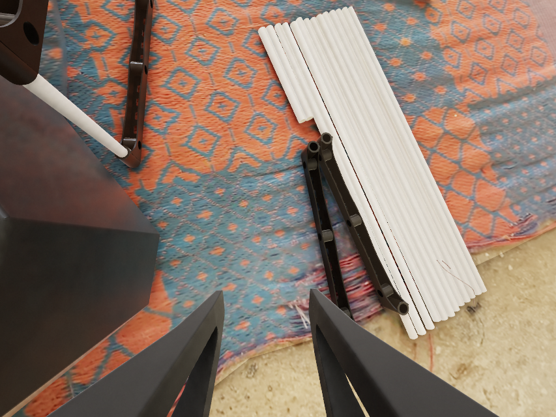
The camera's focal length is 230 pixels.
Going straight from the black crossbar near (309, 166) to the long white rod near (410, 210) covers one hundred ninety-three millimetres.
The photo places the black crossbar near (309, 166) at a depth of three hundred sixty-four millimetres.
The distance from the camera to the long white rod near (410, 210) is three hundred ninety-six millimetres.
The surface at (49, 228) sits one hundred thirteen millimetres from the camera.
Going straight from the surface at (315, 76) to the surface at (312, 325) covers four hundred seventeen millimetres.
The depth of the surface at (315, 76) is three hundred ninety-nine millimetres.
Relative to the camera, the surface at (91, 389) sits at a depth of forty-three millimetres.
